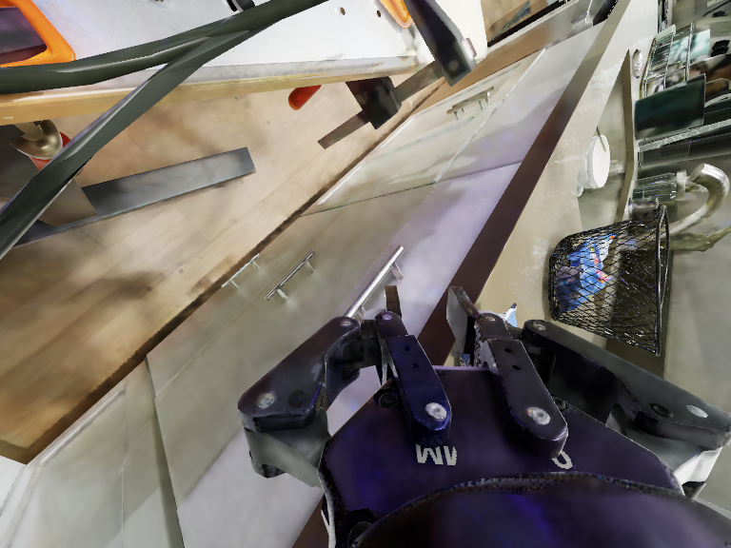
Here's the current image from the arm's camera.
the black basket located at [658, 315] distance from viewpoint: 29 centimeters
dist the cabinet door located at [383, 175] to point [218, 295]: 60 centimeters
distance the dark green container located at [667, 102] to the black basket located at [658, 315]: 102 centimeters
sensor-to-dark green container located at [667, 102] distance: 85 centimeters
depth to the dish rack located at [656, 40]: 122 centimeters
lens-to-point [192, 294] distance: 91 centimeters
